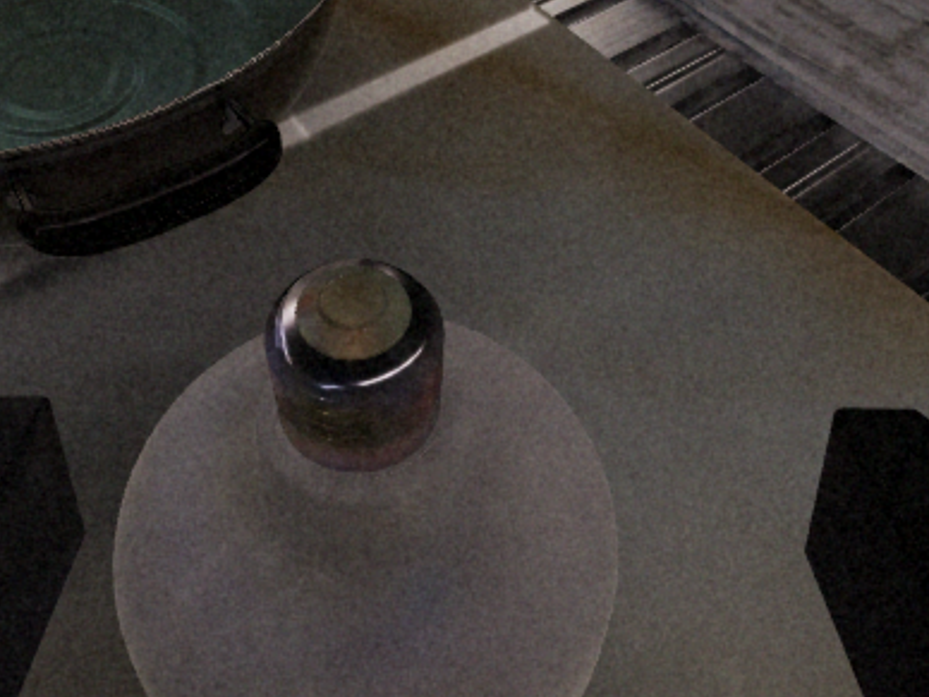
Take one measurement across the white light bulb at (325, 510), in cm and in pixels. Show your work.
Real size: about 9.0 cm
Edge pixels: (119, 510), (612, 510)
Size in pixels = 612 - 119 = 493 px
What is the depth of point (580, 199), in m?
0.393
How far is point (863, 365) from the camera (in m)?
0.344
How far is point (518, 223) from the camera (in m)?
0.384
